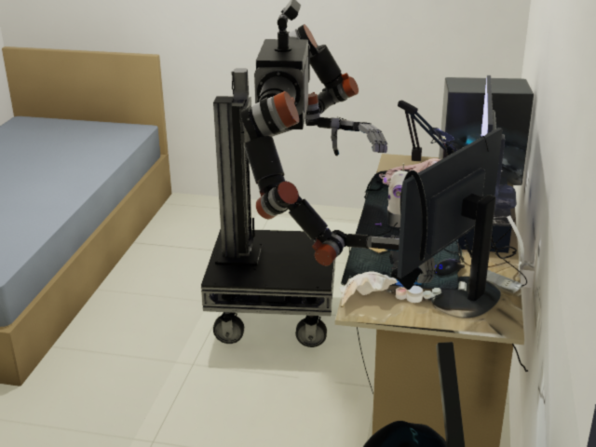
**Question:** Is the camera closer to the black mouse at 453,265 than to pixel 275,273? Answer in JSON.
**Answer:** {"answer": true}

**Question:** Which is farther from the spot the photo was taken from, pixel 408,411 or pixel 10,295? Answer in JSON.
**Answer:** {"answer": "pixel 10,295"}

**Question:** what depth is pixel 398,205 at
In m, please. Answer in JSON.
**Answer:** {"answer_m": 3.16}

